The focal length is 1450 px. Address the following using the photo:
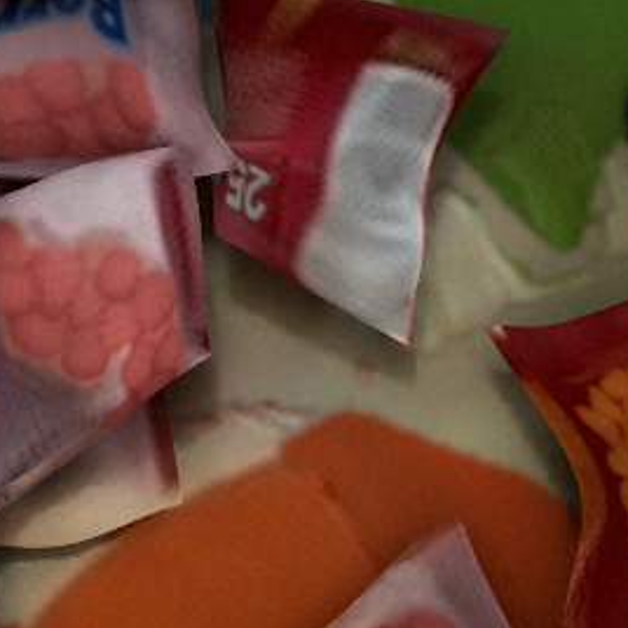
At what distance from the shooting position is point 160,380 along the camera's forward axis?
0.337m

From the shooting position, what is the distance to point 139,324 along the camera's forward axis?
0.335 meters

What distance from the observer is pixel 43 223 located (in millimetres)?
336

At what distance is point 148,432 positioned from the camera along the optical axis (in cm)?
35.6

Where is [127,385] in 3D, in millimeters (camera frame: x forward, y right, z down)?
(333, -43, 16)

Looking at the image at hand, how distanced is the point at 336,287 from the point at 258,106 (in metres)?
0.052

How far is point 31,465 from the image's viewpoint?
0.331 meters

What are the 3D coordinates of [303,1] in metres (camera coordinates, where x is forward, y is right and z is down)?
(0.383, -0.003, -0.083)

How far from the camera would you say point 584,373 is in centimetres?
34.3

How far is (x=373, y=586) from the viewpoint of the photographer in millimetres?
339

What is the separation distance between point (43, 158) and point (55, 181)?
0.016m

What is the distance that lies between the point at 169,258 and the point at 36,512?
0.067 m

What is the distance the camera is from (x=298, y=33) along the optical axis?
37.6cm

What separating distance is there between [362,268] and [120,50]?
8.2 cm

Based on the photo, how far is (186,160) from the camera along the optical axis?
1.151ft

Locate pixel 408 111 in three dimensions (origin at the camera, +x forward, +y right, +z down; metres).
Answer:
(0.359, 0.024, -0.050)

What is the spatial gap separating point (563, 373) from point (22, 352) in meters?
0.126
